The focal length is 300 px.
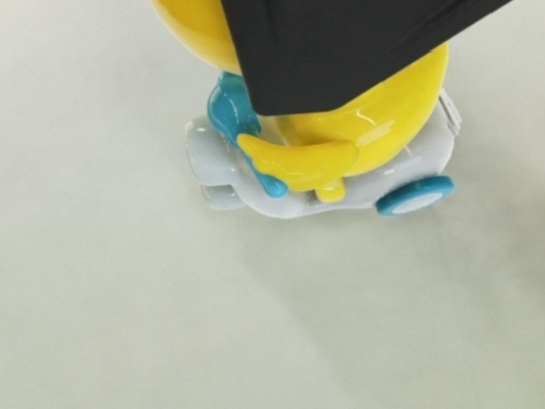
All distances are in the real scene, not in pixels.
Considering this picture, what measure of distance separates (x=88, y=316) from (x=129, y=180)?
0.076 metres

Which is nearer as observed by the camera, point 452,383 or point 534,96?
point 452,383

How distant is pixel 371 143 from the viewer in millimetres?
72

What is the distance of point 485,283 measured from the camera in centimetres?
13.0

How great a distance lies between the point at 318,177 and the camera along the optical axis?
0.223ft

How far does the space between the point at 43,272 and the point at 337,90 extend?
0.201 metres

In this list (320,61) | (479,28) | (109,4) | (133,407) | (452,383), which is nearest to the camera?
(320,61)

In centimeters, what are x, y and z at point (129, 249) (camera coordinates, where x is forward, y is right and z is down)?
(17.2, -7.7, 2.4)

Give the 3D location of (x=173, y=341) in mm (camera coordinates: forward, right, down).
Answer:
(151, -47, 66)

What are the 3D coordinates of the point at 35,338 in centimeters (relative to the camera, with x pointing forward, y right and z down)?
(16.6, -12.1, 6.9)

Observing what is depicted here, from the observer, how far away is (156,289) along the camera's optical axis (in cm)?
16.1

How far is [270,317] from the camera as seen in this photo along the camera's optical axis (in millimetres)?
145

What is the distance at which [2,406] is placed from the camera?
15.8 centimetres

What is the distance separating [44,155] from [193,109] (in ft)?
0.334

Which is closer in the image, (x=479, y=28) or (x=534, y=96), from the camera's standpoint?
(x=534, y=96)

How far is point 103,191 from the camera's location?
0.188m

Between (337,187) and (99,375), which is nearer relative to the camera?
(337,187)

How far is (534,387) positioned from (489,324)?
0.084 ft

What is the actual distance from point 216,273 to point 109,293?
5.8 centimetres

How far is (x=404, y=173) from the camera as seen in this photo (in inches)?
3.30

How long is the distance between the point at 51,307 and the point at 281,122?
0.167 metres

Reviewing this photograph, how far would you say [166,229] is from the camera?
17.1 cm

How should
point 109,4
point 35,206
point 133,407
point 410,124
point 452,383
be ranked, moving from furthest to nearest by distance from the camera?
point 109,4, point 35,206, point 133,407, point 452,383, point 410,124
